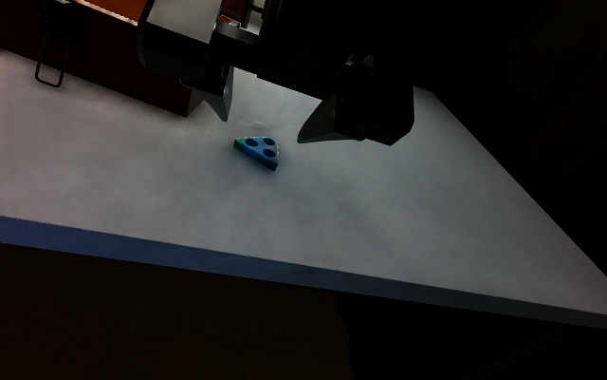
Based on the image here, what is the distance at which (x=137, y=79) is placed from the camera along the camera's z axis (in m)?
0.281

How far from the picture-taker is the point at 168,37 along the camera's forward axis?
6.74 inches

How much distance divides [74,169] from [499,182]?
0.533 meters

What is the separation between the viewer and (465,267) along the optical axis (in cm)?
28.5

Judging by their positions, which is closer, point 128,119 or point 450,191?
point 128,119

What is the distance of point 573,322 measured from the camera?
0.317 m

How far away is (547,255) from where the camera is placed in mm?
361

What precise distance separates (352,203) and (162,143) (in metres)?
0.177

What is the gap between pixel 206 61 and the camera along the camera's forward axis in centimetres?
18.7

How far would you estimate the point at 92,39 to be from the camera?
0.865 ft

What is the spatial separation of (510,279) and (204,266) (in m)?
0.283

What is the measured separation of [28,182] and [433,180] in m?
0.399

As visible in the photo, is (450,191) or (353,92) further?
(450,191)

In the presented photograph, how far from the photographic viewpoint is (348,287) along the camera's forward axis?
0.241m

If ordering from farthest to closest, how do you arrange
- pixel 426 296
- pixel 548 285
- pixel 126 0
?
1. pixel 126 0
2. pixel 548 285
3. pixel 426 296

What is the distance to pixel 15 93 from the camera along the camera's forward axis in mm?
242

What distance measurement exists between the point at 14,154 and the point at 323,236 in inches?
8.59

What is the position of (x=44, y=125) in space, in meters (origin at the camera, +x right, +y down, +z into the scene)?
(-0.192, -0.047, 0.228)

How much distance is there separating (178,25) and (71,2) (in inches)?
5.88

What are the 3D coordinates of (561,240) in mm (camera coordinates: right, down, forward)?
(337, 66, 403)

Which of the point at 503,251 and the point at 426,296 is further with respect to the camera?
the point at 503,251

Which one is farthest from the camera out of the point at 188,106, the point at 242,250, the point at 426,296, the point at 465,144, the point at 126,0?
the point at 465,144

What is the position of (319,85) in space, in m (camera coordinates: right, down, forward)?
(0.010, -0.064, 0.190)
